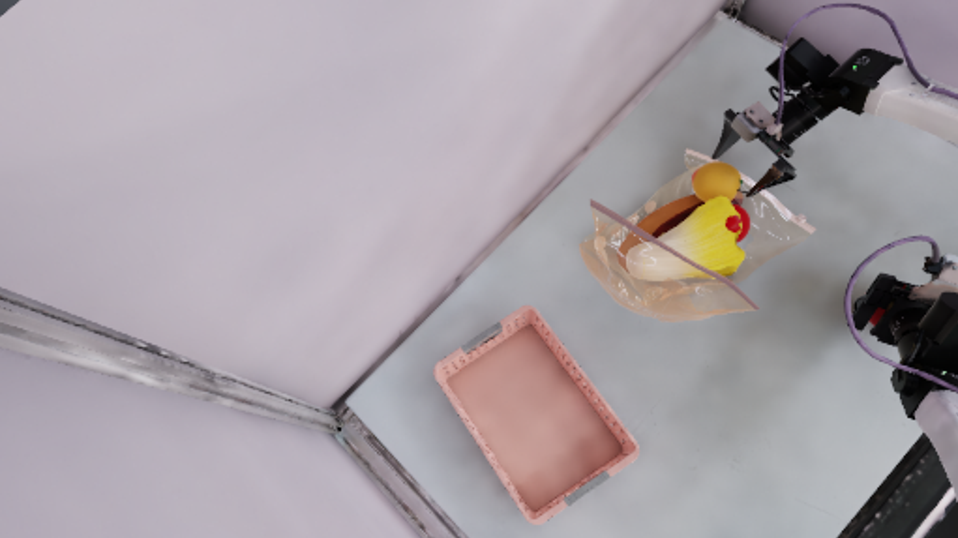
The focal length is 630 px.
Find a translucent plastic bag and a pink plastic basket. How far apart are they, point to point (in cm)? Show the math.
Translucent plastic bag: at (688, 287), depth ~ 83.7 cm
Pink plastic basket: at (514, 405), depth ~ 110.8 cm
Difference across the image ~ 29.2 cm
Depth difference = 110.8 - 83.7 = 27.1 cm
Distance = sqrt(difference across the image**2 + depth difference**2) = sqrt(29.2**2 + 27.1**2) = 39.8 cm
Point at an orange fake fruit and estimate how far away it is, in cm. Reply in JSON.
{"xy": [711, 184], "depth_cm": 108.9}
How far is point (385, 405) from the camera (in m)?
1.15
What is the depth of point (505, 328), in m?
1.10
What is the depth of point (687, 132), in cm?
122.9
